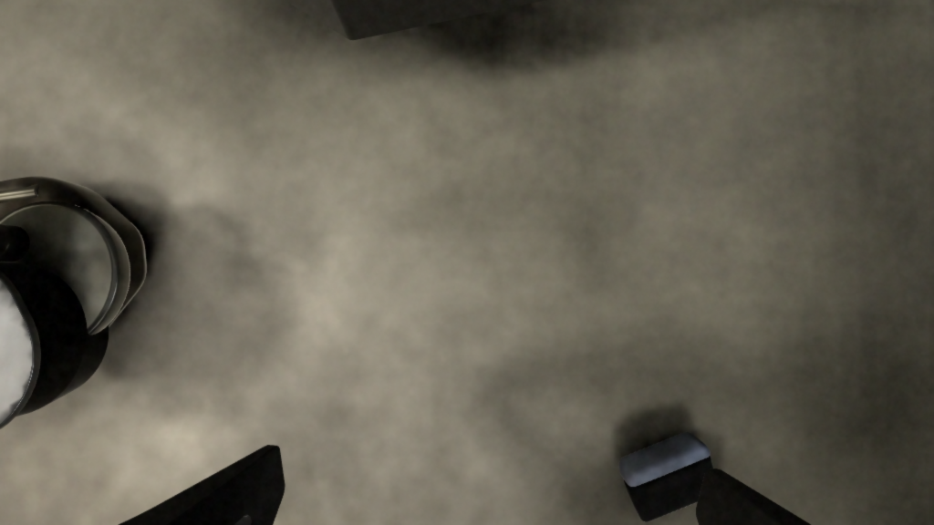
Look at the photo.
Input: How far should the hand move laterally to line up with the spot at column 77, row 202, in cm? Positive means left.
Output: +13.7
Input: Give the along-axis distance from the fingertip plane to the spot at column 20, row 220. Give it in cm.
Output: 4.3
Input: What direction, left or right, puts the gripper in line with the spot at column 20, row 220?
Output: left
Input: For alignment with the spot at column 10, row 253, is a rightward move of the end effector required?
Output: no
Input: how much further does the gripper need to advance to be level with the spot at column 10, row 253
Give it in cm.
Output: 3.5
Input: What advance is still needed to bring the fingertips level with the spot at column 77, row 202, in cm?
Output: 5.4
